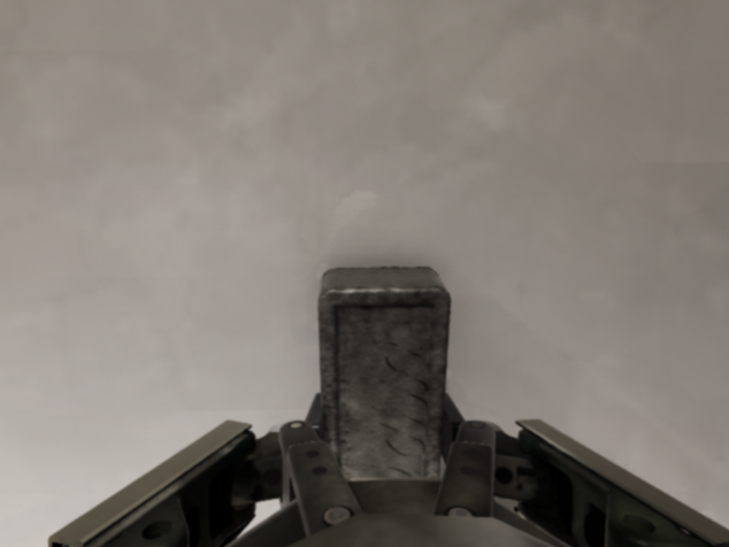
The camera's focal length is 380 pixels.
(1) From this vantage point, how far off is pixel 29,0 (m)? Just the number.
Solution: 0.16
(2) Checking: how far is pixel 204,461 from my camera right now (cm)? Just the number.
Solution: 11
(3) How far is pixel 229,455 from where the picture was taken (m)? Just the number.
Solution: 0.11
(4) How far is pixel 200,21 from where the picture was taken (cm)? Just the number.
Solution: 16
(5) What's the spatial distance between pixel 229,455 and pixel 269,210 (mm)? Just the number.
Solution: 108
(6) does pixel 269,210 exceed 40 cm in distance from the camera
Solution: nope
